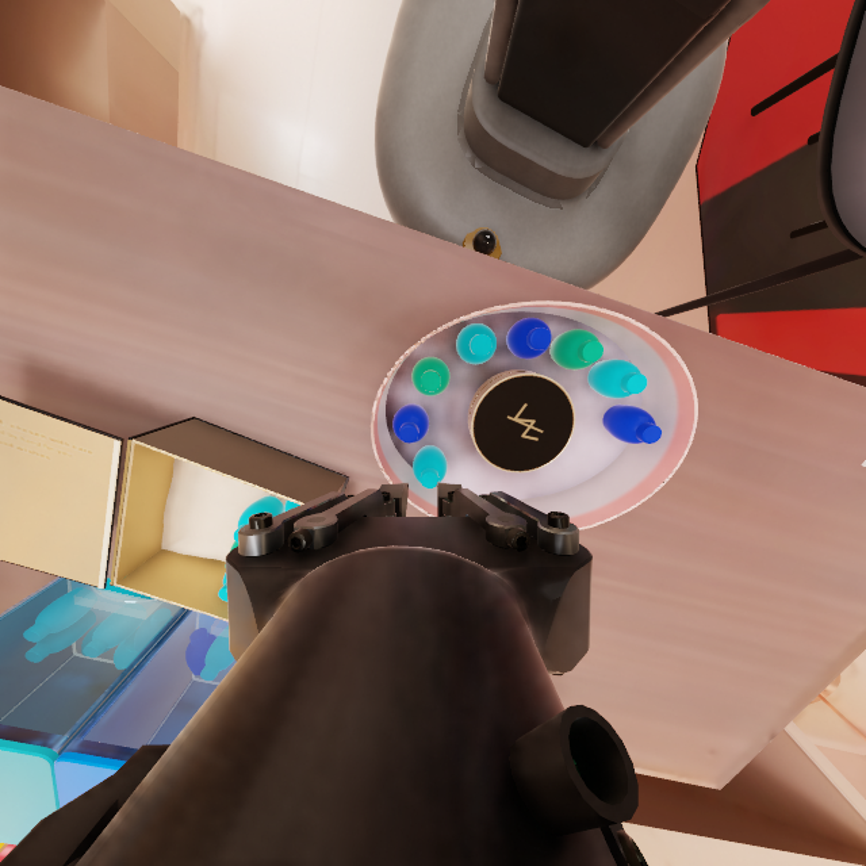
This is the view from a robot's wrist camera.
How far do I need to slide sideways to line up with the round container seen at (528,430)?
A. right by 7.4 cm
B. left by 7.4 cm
A
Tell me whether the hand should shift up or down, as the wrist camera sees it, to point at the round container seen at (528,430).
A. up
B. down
A
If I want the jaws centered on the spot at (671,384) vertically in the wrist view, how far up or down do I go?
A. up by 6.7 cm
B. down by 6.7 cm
A
